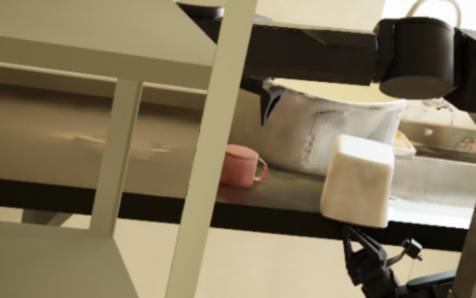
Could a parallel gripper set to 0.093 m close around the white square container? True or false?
false
